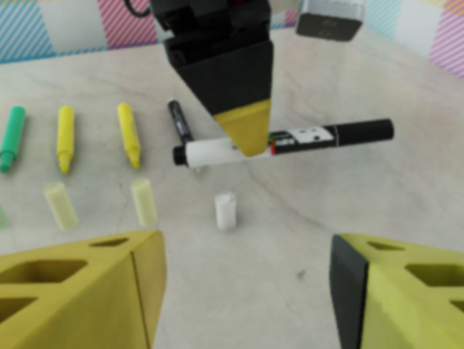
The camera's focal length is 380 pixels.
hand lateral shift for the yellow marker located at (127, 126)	14.1 cm left
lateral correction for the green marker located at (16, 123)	left
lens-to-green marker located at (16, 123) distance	42.0 cm
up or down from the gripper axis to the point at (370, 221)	down
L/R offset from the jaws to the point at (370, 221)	9.8 cm right
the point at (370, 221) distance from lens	32.3 cm
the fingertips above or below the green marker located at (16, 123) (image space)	below
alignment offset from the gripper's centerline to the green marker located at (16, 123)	26.7 cm left, 7.9 cm down
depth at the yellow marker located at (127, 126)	41.4 cm
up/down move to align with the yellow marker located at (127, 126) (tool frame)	8.0 cm down
